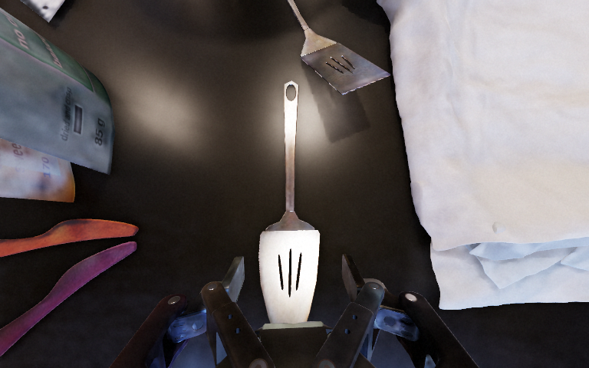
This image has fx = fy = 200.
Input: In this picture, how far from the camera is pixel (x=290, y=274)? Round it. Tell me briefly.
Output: 19 cm, roughly.
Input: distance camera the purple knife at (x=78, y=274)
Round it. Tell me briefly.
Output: Close to 19 cm.
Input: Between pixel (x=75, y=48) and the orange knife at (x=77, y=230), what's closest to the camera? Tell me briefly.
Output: The orange knife at (x=77, y=230).
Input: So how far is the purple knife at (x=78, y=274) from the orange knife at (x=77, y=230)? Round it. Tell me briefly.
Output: Looks like 4 cm.
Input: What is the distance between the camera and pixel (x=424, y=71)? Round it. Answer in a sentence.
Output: That's 21 cm.
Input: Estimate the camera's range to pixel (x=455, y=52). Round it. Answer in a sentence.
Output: That's 22 cm.
